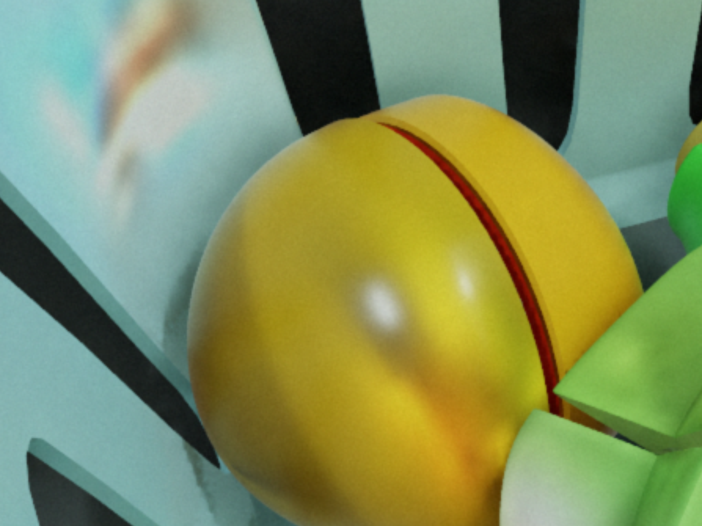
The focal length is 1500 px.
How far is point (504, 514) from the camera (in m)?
0.17
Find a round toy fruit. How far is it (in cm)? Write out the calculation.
Position in the image: (316, 294)
Edge pixels: (293, 524), (455, 174)
Apparent span = √((455 - 293)² + (524 - 174)²) = 386 px
Physical span ≈ 4.8 cm
Depth = focal length × physical span / apparent span = 1500 × 4.8 / 386 = 18.7 cm
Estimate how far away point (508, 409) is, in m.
0.17
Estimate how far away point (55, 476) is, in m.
0.22
